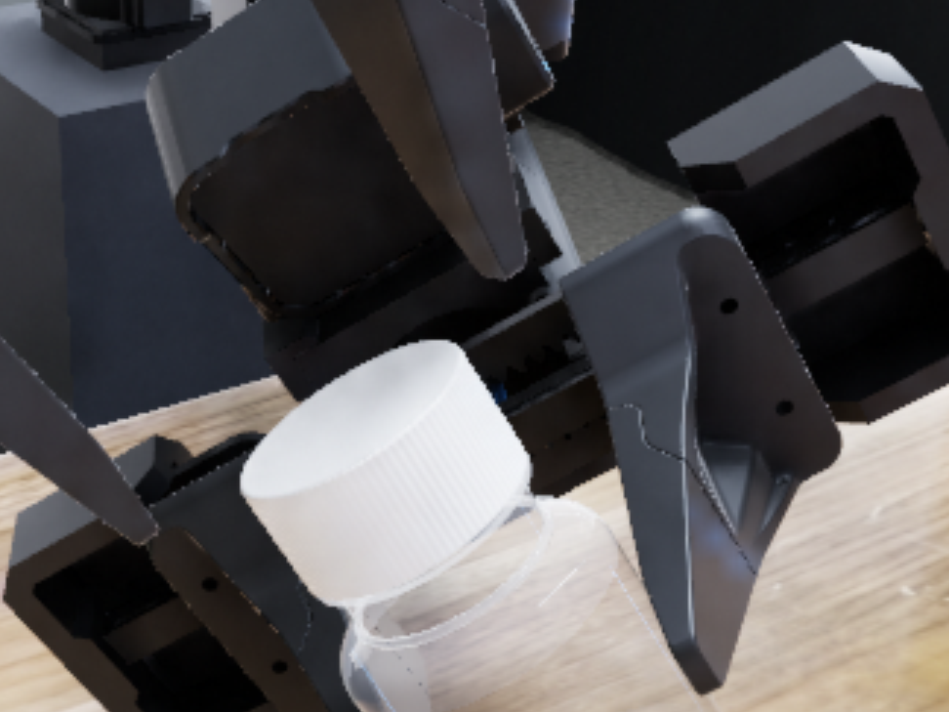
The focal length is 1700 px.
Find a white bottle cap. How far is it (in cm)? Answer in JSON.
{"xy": [344, 464], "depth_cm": 22.6}
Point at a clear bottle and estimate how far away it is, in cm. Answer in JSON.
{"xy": [537, 666], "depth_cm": 23.2}
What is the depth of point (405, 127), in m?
0.24
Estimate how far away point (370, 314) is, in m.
0.32
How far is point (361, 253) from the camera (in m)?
0.32
